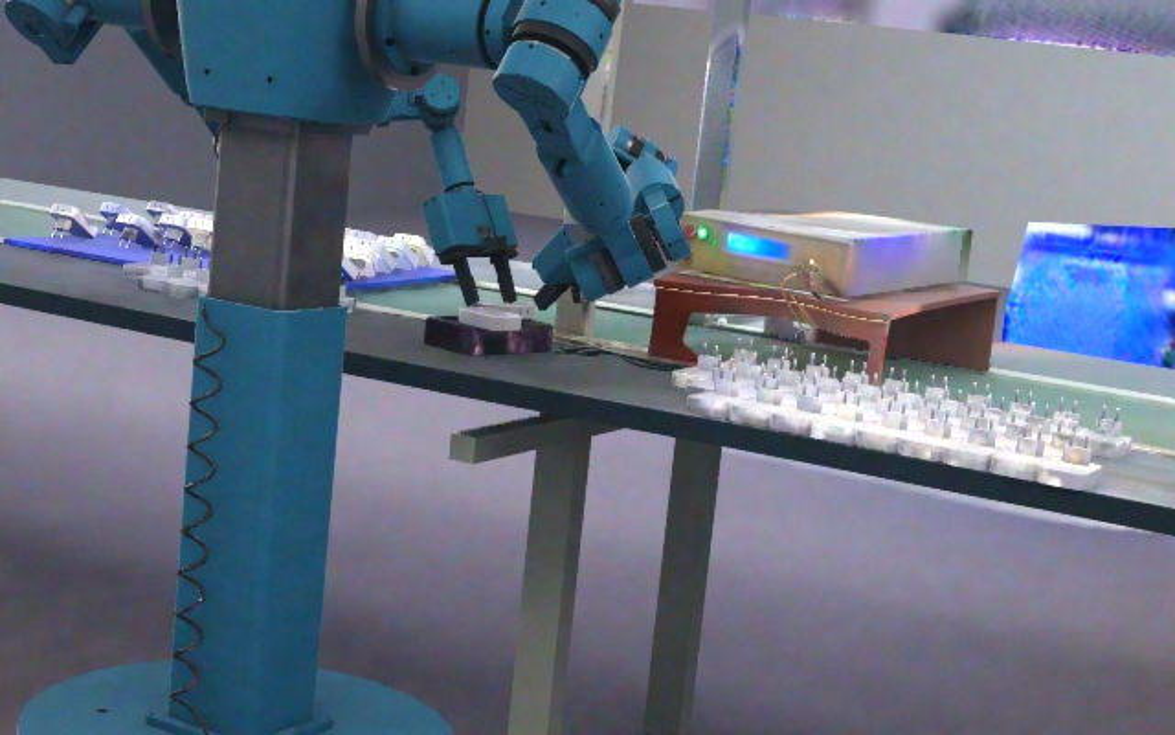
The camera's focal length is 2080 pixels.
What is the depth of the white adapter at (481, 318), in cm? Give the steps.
Actual span ≈ 9.2 cm
Edges: (458, 318), (520, 318)
Span in pixels = 520 - 458 = 62 px
Depth = focal length * actual span / span in pixels = 2080 * 9.2 / 62 = 308.6 cm
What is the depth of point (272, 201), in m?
2.52
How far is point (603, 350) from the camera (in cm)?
314.1
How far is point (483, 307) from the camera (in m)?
3.05
